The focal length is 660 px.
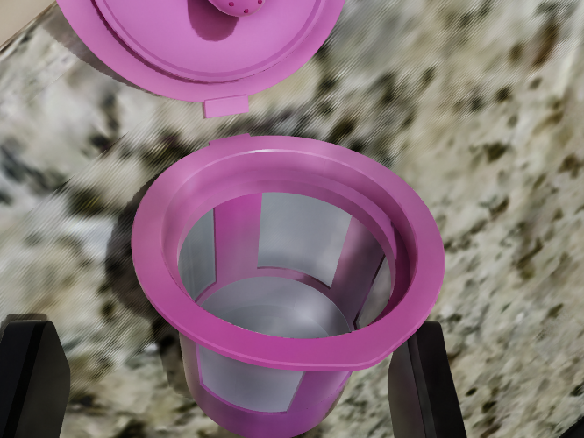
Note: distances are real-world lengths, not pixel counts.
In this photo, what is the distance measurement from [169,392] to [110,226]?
52mm

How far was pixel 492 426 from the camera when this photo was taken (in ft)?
0.779

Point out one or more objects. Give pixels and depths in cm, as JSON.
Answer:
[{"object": "pink cup", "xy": [262, 339], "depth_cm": 9.6}]

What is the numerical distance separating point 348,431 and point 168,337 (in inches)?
3.09

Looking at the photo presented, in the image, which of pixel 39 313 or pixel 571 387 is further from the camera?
pixel 571 387

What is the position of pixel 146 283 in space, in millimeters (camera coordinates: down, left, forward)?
(10, 22, 100)

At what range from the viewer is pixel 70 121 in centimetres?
11.5

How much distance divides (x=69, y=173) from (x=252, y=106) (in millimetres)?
36

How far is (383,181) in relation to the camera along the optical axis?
122 mm

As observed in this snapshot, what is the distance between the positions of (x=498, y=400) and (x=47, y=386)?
0.543ft

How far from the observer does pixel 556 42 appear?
152 millimetres

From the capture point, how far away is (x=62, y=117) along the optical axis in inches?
4.50

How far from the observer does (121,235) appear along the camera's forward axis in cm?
12.9

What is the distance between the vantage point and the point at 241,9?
3.88 inches

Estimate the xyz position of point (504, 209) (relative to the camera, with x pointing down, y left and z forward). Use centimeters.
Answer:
(-0.2, -5.5, 17.6)

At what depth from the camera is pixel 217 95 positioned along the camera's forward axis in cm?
12.1

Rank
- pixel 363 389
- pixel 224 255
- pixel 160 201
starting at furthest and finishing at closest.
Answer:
pixel 363 389 → pixel 224 255 → pixel 160 201

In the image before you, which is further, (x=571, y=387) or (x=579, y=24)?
(x=571, y=387)
